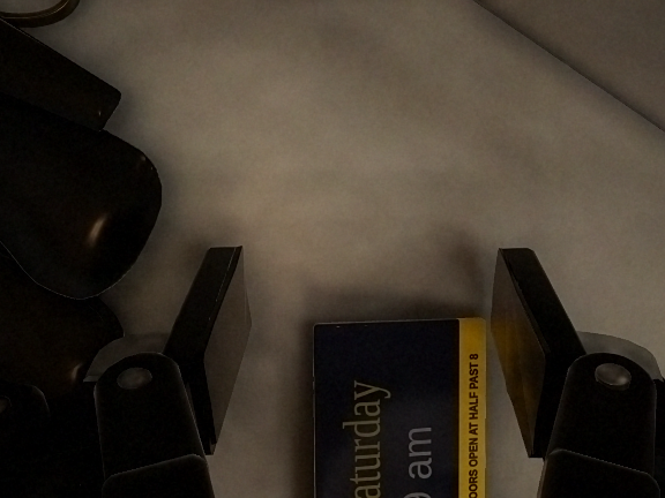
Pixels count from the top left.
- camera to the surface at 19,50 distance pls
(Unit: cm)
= 14.3
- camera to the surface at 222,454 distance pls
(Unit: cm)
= 15.6
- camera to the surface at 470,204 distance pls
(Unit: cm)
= 14.9
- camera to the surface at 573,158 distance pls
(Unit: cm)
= 14.8
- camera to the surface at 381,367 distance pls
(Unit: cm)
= 14.5
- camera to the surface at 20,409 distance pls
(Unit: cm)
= 9.1
